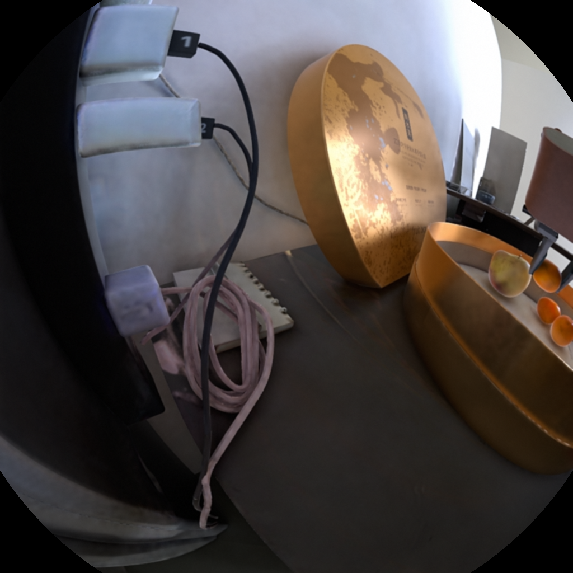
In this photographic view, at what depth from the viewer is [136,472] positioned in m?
0.113

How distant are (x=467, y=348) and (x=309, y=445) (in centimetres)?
11.9

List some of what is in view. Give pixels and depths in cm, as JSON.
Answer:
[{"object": "apple", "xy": [507, 264], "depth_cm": 21.9}, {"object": "gold round box lid", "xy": [364, 208], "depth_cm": 19.4}, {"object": "orange fruit", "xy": [549, 283], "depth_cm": 14.6}, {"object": "pink coiled cable", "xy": [250, 372], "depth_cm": 12.8}]

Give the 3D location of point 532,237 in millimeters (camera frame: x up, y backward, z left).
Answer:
(324, -908, -1629)

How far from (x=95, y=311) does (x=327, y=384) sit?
149 millimetres

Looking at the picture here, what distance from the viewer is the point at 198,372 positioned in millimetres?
114

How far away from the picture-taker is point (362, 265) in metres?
0.210

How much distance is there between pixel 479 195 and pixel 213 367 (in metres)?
1.323

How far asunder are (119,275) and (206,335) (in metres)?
0.073

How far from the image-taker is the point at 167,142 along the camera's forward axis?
0.087 metres

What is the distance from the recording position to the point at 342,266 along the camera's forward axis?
23.3cm

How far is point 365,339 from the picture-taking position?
183 mm

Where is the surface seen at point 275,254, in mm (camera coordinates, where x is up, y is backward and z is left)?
(41, -299, 14)

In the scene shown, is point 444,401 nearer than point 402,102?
Yes

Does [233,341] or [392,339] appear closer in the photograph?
[233,341]

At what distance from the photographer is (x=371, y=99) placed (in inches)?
7.11

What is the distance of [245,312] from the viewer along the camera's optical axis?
0.140 m

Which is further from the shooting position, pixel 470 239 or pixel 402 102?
pixel 470 239
